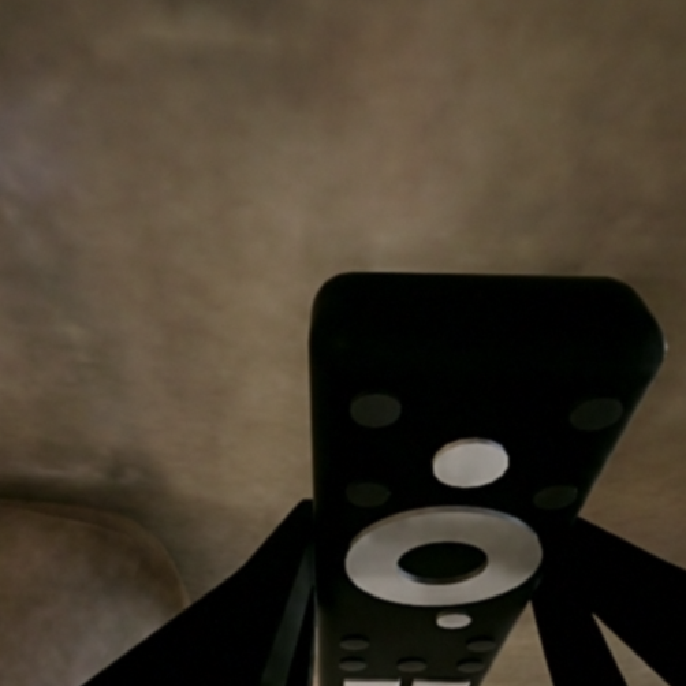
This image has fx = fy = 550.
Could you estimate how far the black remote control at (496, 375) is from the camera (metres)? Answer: It's 0.057 metres away.
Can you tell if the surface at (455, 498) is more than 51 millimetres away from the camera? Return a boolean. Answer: True
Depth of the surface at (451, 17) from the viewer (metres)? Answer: It's about 0.075 metres away.
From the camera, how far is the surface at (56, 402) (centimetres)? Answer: The surface at (56, 402) sits about 12.9 centimetres away.
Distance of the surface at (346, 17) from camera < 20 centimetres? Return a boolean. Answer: True
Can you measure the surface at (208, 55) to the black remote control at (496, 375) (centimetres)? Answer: About 6.0 centimetres, straight-line.
